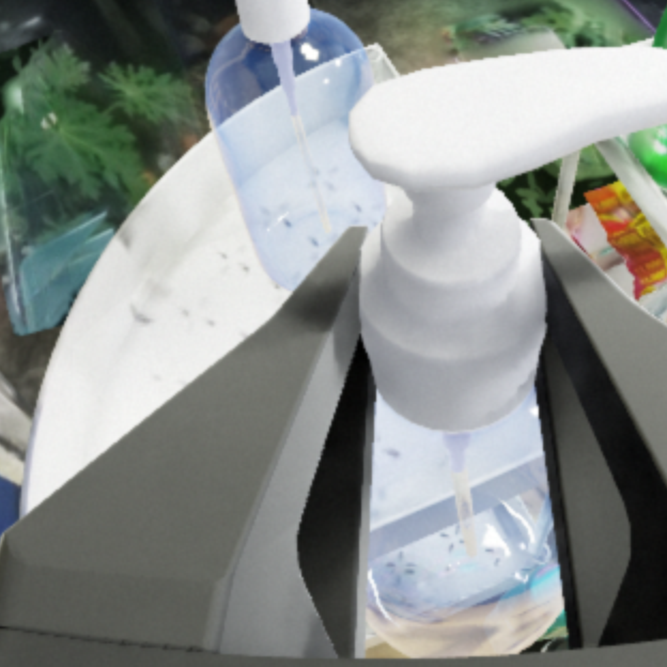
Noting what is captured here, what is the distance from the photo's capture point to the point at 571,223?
2.058 feet

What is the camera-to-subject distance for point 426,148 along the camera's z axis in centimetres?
7.3

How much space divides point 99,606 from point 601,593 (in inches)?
2.68

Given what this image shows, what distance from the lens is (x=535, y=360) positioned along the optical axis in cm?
10.6

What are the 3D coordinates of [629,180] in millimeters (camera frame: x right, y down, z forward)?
(179, -91, 442)

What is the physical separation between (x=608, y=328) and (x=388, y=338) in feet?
0.10

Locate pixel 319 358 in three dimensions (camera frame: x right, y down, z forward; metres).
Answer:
(-0.001, 0.002, 0.077)

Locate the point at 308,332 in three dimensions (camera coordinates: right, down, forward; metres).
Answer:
(-0.003, 0.000, 0.081)

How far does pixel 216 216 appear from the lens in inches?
17.23

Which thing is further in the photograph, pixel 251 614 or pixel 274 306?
pixel 274 306

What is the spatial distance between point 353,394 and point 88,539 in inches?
2.33

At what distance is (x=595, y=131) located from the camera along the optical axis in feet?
0.24

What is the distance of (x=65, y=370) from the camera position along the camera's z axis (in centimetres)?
35.5

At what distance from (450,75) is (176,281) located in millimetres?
355

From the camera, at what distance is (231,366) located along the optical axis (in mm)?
76

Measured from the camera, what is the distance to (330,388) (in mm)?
82

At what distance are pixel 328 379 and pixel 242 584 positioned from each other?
3.3 cm

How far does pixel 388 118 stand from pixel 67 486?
46 mm

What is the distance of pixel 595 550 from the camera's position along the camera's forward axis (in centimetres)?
9.5

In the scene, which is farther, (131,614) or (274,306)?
(274,306)
